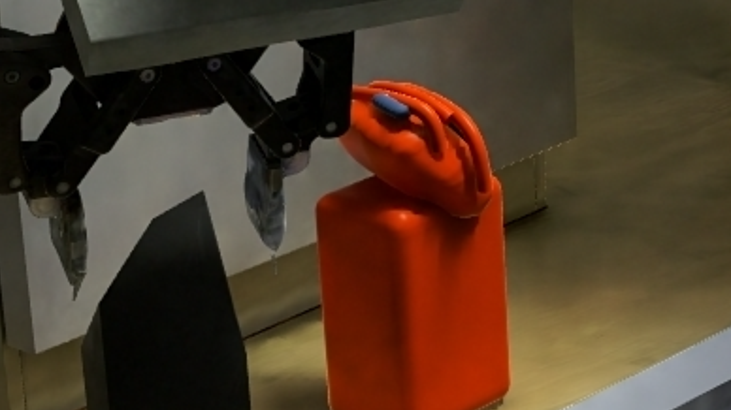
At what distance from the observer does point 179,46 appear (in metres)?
0.78

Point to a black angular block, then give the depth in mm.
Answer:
(159, 301), 962 mm

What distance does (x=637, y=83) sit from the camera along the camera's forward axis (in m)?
1.56

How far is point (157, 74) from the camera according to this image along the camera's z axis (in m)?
0.89

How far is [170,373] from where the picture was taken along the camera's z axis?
3.150 ft

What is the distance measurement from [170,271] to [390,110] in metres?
0.12

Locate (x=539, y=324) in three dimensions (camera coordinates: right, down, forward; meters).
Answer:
(0.086, 0.059, 1.174)

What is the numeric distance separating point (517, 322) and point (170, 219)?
10.15 inches

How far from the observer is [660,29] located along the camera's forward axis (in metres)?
1.69

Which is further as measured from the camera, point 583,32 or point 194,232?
point 583,32

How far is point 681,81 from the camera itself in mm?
1560

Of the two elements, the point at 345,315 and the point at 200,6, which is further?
the point at 345,315

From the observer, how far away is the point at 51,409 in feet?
3.60

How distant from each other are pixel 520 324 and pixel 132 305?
0.904ft

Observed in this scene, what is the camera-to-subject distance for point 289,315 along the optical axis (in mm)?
1199

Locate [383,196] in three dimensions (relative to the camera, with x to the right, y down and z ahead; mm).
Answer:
(8, -4, 1036)

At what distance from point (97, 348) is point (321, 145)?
230mm
